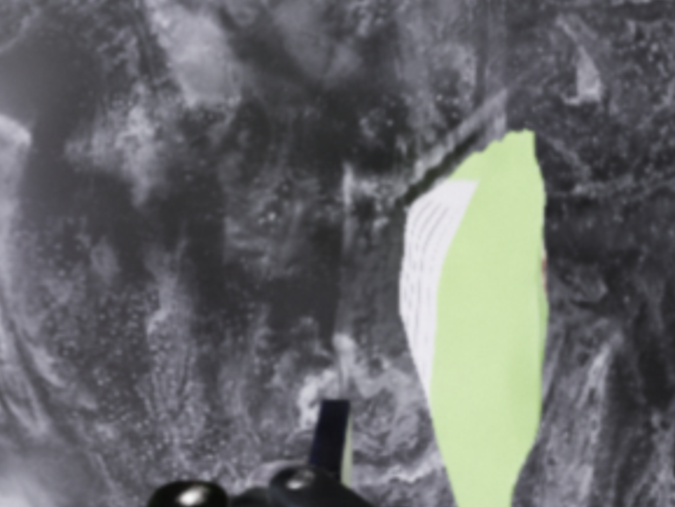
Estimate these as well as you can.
distance camera pixel column 444, row 195
(A) 24.2 inches
(B) 11.6 inches
(C) 50.5 inches
B
Camera-to-green snack bag at column 486, row 377 range?
(A) 23.3 inches
(B) 8.3 inches
(C) 13.9 inches
B
Tell me which of pixel column 407, row 311 and pixel column 517, row 164 is more distant from the lens.
(A) pixel column 407, row 311
(B) pixel column 517, row 164
A
Tell me whether pixel column 465, row 293 is closer to the camera than pixel column 503, row 452.
(A) Yes
(B) No
B
